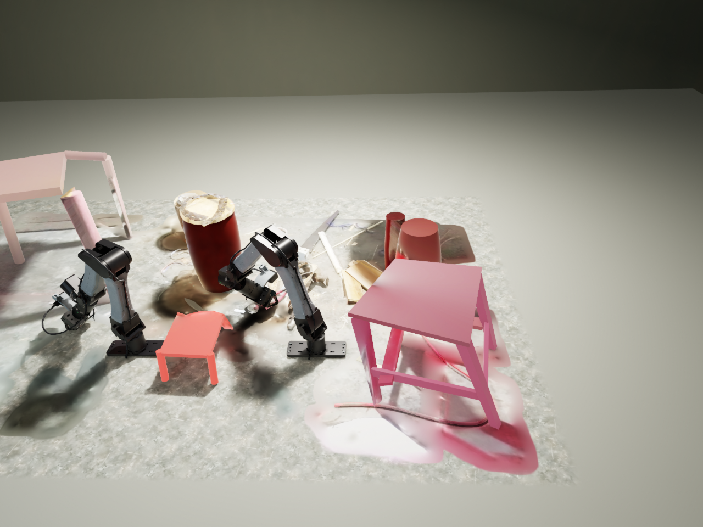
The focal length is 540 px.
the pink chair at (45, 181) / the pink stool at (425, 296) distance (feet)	4.6
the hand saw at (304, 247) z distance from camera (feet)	7.7
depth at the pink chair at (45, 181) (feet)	6.3
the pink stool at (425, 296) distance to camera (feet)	5.1
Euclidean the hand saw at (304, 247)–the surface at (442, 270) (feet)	2.8
